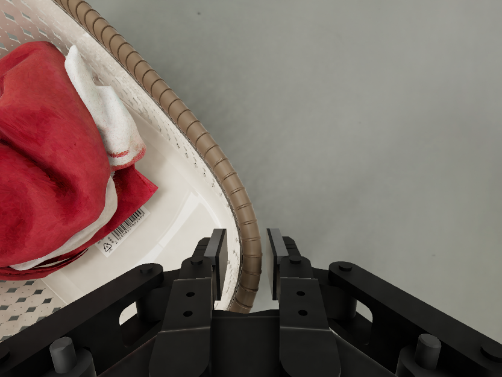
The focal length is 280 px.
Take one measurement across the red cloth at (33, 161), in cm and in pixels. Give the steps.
Real span ≈ 18.5 cm
Edge pixels: (12, 280), (54, 45)
Apparent span = √((54 - 12)² + (280 - 45)²) = 239 px
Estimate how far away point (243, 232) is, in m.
0.128
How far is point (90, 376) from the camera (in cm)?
7.6
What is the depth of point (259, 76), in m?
0.284
